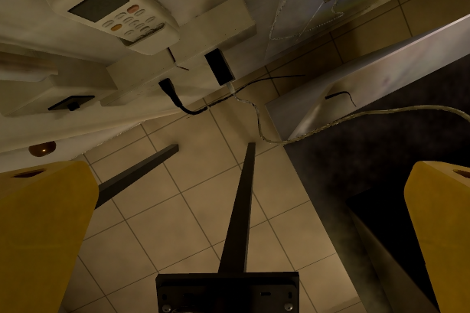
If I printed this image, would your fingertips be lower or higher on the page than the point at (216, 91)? lower
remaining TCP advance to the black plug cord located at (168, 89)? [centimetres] approx. 33.0 cm
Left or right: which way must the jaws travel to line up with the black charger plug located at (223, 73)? left
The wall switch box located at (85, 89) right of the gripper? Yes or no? no
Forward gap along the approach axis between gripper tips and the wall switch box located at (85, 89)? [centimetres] approx. 22.3 cm
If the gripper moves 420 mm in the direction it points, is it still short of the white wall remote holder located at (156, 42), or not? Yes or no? no
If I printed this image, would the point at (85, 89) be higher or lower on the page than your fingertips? higher
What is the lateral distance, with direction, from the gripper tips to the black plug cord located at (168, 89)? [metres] left by 0.135 m
